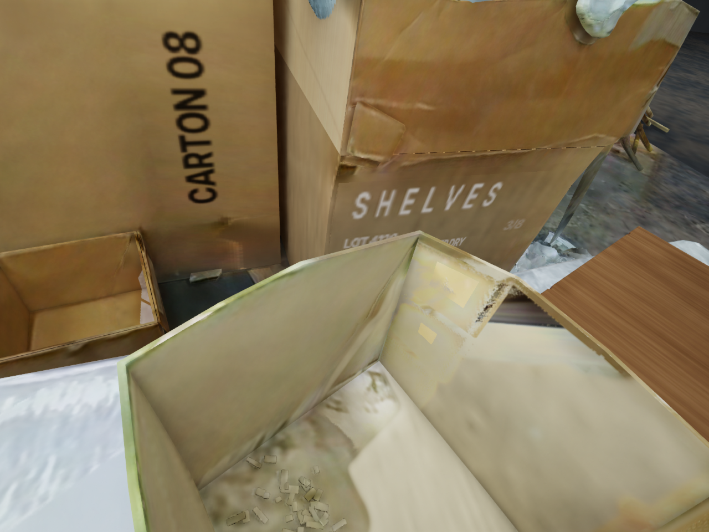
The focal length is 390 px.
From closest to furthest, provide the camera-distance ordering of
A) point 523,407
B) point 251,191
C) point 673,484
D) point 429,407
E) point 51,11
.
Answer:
point 673,484
point 523,407
point 429,407
point 51,11
point 251,191

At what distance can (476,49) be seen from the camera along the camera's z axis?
674 millimetres

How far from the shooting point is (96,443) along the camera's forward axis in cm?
31.4

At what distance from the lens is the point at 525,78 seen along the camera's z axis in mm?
752

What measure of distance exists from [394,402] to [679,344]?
322 millimetres

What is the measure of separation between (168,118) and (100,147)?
183mm

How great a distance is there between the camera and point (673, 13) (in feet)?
2.481

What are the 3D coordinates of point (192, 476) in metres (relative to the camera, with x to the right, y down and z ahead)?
(-0.115, 0.149, 0.277)

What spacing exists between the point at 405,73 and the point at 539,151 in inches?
16.91

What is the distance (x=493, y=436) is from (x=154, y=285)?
40.18 inches

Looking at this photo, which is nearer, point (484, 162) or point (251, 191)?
point (484, 162)

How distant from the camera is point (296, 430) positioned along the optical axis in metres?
0.340

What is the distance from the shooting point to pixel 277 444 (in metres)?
0.329

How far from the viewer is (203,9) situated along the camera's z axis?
34.70 inches

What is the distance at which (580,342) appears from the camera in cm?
23.9

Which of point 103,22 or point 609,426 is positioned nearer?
point 609,426

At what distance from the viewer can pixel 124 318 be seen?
1231 mm

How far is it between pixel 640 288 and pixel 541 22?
1.611 feet

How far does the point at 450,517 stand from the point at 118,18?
1.069 metres

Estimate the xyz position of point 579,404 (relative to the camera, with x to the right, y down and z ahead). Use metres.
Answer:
(0.141, 0.087, 0.245)

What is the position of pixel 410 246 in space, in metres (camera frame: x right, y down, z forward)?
(0.043, -0.015, 0.297)

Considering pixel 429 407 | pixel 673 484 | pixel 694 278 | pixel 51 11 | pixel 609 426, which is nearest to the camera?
pixel 673 484

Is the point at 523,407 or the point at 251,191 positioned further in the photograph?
the point at 251,191
